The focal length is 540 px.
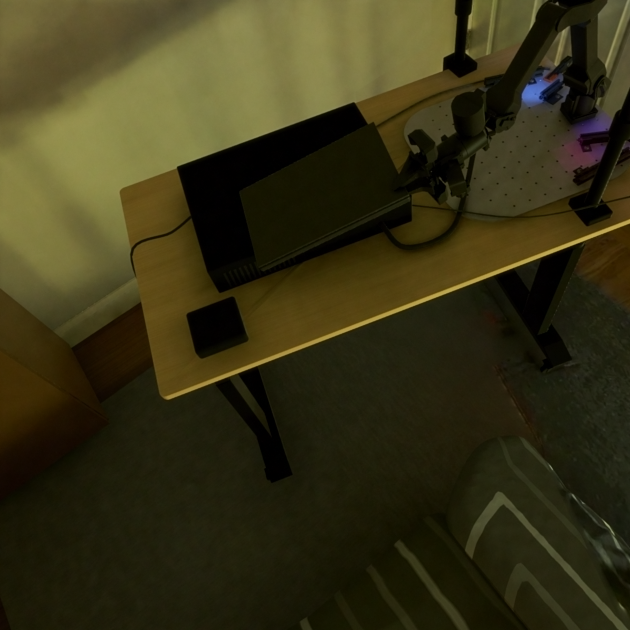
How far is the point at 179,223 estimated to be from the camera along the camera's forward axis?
4.526 feet

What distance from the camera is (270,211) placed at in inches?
46.64

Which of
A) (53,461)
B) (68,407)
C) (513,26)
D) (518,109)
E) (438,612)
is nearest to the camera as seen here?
(518,109)

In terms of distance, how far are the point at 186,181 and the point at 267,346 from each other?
0.48m

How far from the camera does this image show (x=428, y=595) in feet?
4.34

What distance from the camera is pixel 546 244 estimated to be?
1.18 metres

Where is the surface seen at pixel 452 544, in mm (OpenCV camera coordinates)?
(346, 579, 1367)

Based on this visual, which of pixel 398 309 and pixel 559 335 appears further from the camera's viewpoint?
pixel 559 335

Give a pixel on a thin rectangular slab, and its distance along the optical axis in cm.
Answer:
(347, 169), 115.1 cm

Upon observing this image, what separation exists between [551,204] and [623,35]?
1.05m

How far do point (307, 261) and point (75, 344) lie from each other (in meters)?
1.52

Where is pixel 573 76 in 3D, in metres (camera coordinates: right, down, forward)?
(0.576, -0.532, 1.207)

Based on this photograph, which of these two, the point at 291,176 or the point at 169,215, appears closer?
the point at 291,176

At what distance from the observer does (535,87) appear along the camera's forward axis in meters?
1.42

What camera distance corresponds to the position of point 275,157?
1317 mm

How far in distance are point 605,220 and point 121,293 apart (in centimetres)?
184.8

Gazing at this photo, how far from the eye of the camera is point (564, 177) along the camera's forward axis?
125.5cm

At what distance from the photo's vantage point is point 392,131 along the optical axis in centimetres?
142.6
